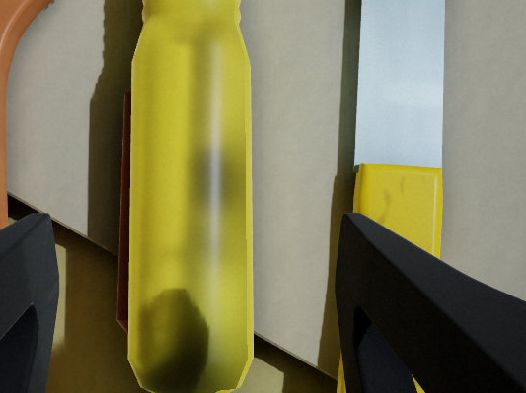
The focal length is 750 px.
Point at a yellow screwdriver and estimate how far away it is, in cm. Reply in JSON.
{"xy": [170, 259], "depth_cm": 15.3}
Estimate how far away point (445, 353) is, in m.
0.067
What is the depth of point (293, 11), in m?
0.188
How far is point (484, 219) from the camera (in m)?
0.180
